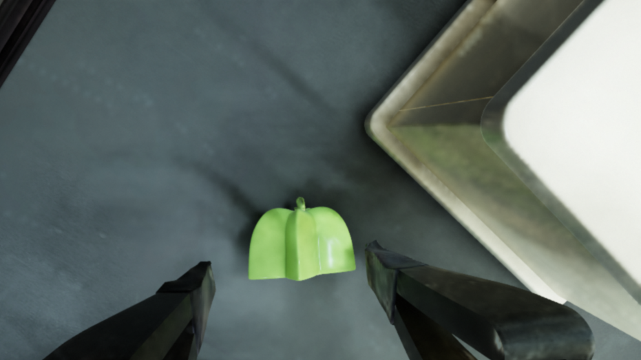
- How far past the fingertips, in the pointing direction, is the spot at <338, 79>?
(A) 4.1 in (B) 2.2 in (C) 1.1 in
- (B) 2.2 in
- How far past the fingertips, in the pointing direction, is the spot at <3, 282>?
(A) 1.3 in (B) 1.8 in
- (A) 1.3 in
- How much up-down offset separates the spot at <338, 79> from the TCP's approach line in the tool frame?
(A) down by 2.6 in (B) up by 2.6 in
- (B) up by 2.6 in
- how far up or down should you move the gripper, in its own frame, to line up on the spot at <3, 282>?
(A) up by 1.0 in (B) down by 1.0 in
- (B) down by 1.0 in
